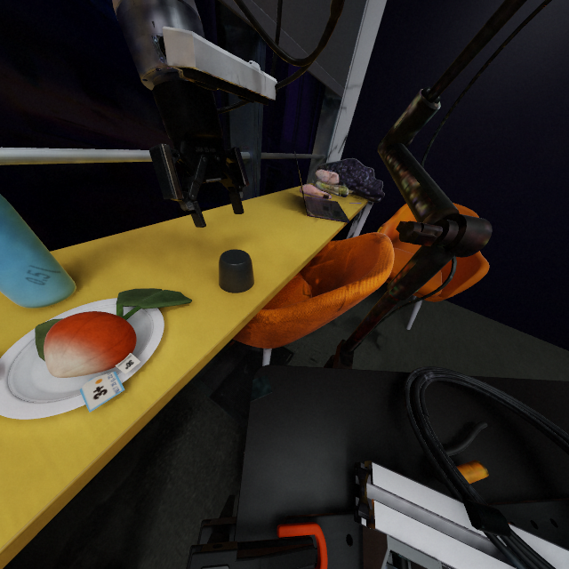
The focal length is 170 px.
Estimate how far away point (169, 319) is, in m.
0.305
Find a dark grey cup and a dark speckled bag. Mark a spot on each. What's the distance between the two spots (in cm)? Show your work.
Dark grey cup: at (237, 280), depth ≈ 35.5 cm
Dark speckled bag: at (358, 181), depth ≈ 110.6 cm
Gap across the image ≈ 86.0 cm
Depth gap = 110.6 − 35.5 = 75.1 cm
Straight-line distance = √(gap across the image² + depth gap²) = √(86.0² + 75.1²) = 114.2 cm
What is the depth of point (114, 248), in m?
0.427
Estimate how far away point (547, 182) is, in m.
1.072
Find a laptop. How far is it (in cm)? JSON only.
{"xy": [316, 204], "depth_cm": 91.6}
